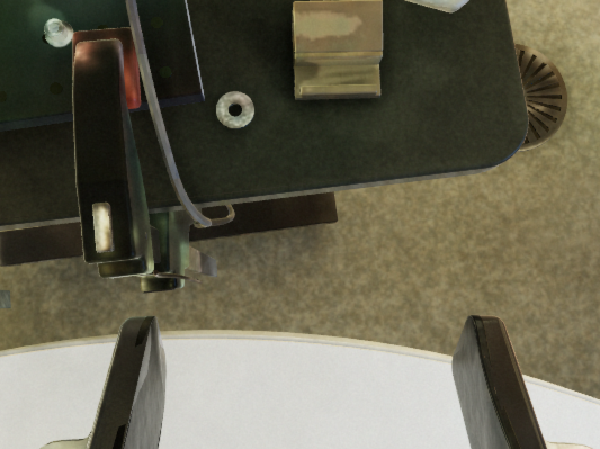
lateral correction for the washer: Left
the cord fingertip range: 0.145 m
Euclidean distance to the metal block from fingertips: 0.169 m
